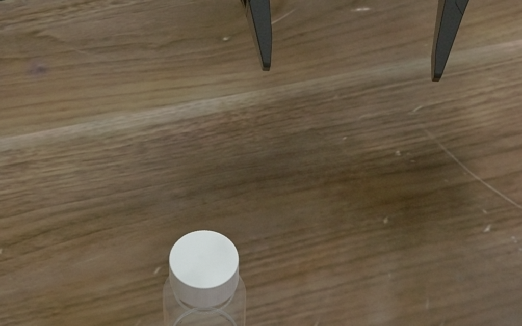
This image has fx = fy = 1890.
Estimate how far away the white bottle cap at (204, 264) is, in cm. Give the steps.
Actual size ≈ 4.1 cm
Edge pixels: (204, 230), (204, 306)
Size in the image = 306 − 230 = 76 px
Distance = focal length × actual size ÷ size in the image = 1890 × 4.1 ÷ 76 = 102.0 cm
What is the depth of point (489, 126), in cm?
116.2
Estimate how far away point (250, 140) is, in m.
1.153
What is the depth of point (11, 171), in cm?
113.6
